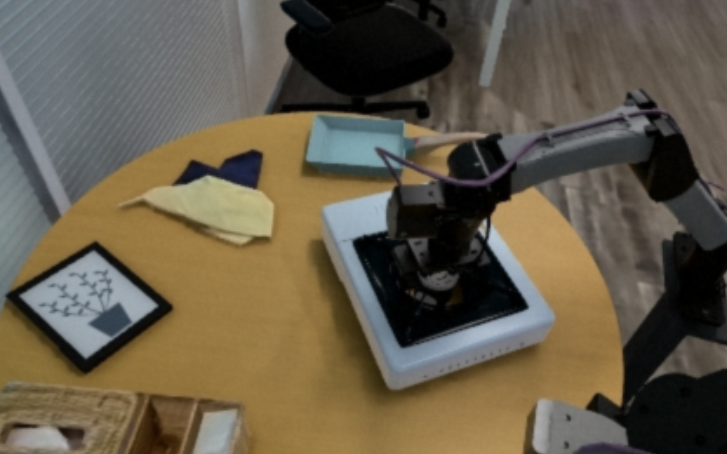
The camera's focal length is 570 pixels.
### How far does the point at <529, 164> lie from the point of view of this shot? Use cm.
67.6 cm.

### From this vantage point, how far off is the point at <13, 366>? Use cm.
84.9 cm.

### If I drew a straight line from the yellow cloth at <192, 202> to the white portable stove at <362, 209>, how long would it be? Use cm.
32.9 cm.

